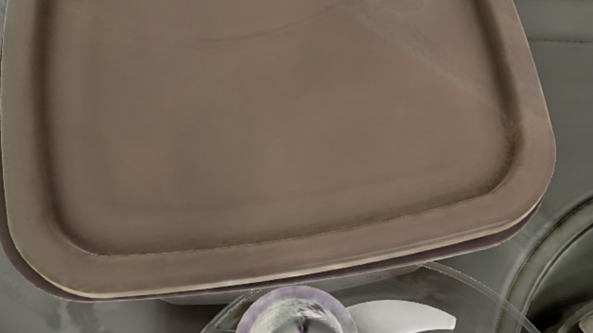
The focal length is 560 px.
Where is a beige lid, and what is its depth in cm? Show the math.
Location: (395, 92)
Endpoints: (0, 105), (525, 36)
Apparent span = √((525 - 0)² + (105 - 36)²) = 530 px
Real span ≈ 16.3 cm
Distance = focal length × real span / apparent span = 560 × 16.3 / 530 = 17.2 cm
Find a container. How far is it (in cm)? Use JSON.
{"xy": [7, 241], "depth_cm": 15.7}
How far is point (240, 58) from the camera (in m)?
0.181
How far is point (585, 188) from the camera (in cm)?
25.2
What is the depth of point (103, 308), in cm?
23.0
